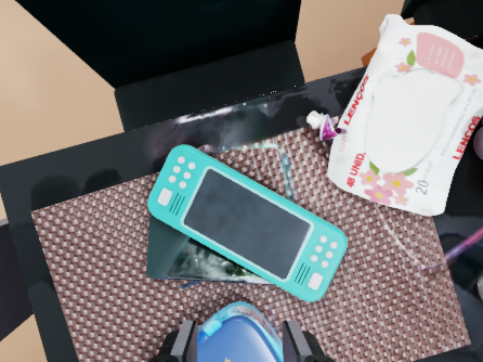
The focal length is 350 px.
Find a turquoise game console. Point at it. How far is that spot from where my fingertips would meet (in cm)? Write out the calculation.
Where the fingertips would meet: at (240, 344), depth ≈ 17.2 cm
Turquoise game console: at (310, 253), depth ≈ 38.2 cm
Ahead = object depth − fingertip depth = 38.2 − 17.2 = 21.0 cm
Right of the fingertips ≈ 8.0 cm
Down from the fingertips ≈ 2.0 cm
Distance = √(ahead² + right² + down²) = √(21.0² + 8.0² + 2.0²) = 22.6 cm
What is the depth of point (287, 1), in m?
0.633
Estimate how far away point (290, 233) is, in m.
0.381
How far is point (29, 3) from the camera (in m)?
0.488
